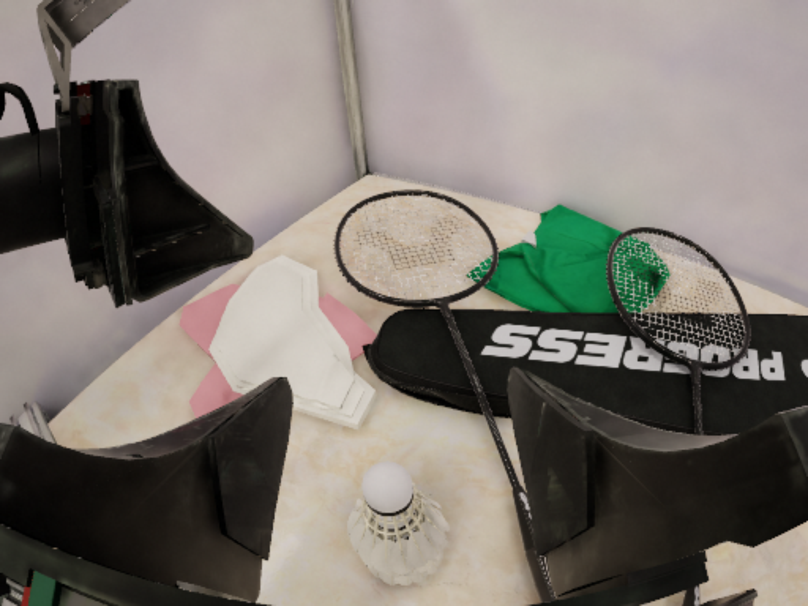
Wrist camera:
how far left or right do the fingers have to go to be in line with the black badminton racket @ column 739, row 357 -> Best guess: 36.4 centimetres right.
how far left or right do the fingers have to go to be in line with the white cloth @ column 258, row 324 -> Best guess: 16.2 centimetres left.
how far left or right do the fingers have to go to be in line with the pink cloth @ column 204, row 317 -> Best guess: 25.1 centimetres left.
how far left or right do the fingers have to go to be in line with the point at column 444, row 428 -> Best guess: 4.1 centimetres right.
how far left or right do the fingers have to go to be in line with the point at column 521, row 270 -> Best guess: 15.8 centimetres right.
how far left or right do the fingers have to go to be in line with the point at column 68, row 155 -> Best guess: 13.9 centimetres left.
